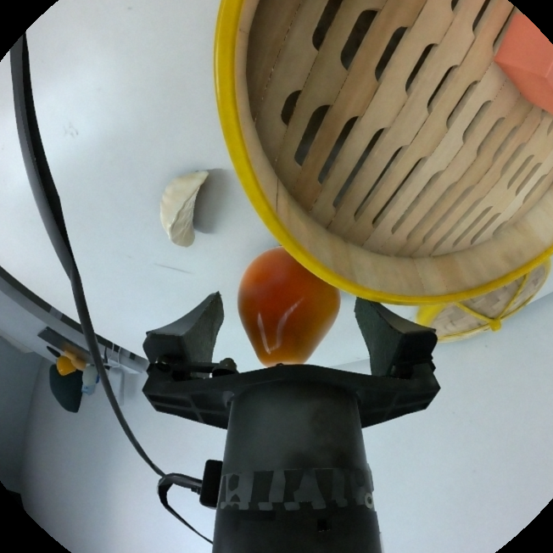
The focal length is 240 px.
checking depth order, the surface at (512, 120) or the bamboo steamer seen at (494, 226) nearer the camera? The surface at (512, 120)
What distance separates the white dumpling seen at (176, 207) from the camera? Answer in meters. Approximately 0.128 m
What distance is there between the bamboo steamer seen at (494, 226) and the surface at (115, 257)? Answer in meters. Approximately 0.328 m
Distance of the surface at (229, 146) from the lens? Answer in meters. Approximately 0.063 m
